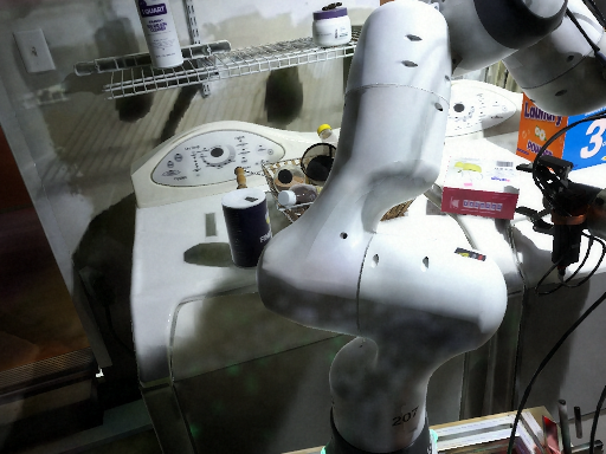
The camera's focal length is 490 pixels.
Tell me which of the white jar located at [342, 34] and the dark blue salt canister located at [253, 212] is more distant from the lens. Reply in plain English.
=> The white jar is deeper.
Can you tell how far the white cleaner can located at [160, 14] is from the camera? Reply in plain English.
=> The white cleaner can located at [160, 14] sits about 1.21 m away.
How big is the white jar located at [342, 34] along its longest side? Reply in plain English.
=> That's around 0.10 m.
